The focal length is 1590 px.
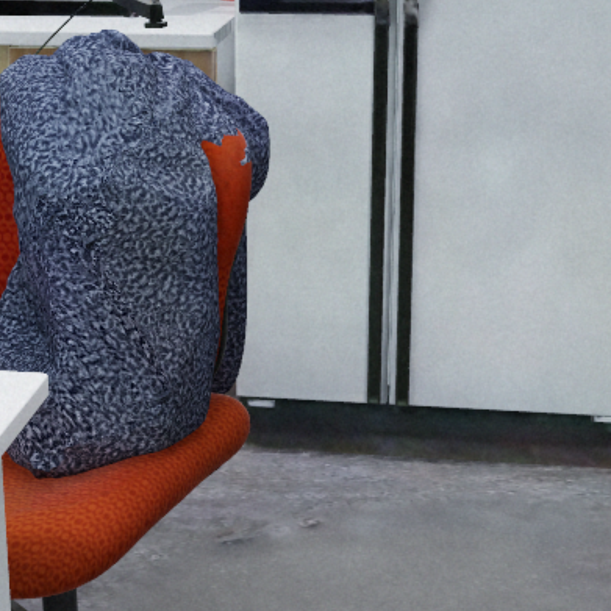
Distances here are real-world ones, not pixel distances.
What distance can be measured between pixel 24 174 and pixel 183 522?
115.7 cm

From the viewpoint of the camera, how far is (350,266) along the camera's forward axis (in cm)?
328.7

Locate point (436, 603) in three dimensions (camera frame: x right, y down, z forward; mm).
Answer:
(233, 529, 2818)

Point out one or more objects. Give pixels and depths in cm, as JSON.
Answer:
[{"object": "orange chair", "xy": [46, 543], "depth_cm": 196.7}, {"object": "refrigerator door", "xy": [478, 207], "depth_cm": 321.6}, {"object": "blanket", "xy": [124, 364], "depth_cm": 212.5}]

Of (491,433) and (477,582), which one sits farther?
(491,433)

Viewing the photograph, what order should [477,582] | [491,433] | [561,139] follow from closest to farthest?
1. [477,582]
2. [561,139]
3. [491,433]

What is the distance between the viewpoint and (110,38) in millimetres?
2336

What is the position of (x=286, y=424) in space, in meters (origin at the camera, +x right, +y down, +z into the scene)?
(-0.041, 0.257, 3.425)

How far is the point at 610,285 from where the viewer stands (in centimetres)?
322.7

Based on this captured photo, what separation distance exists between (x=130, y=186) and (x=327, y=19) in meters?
1.156

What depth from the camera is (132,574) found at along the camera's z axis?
2916 millimetres

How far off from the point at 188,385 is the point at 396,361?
4.004 feet

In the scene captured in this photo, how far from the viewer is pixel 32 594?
1965 mm

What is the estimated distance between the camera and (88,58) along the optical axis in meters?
2.221

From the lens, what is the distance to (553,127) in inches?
123.97

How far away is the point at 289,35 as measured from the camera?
3.164m

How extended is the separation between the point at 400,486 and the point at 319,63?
2.898 feet

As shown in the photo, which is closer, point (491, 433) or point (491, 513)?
point (491, 513)
